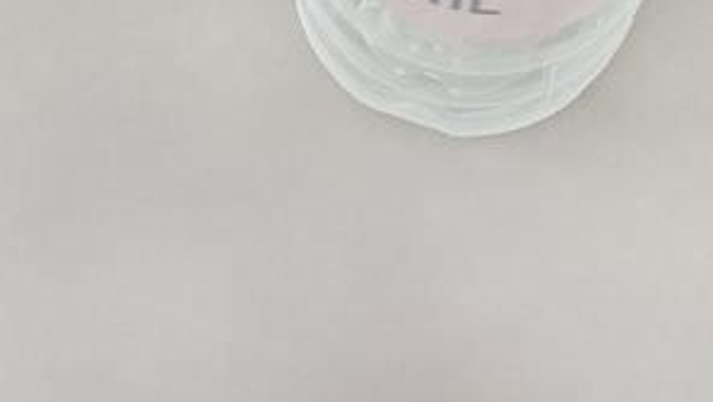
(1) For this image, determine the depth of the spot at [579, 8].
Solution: 36.8 cm
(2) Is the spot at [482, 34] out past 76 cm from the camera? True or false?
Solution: False
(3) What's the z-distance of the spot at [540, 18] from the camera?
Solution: 36.6 cm
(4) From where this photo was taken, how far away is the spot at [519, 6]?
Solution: 35.9 cm
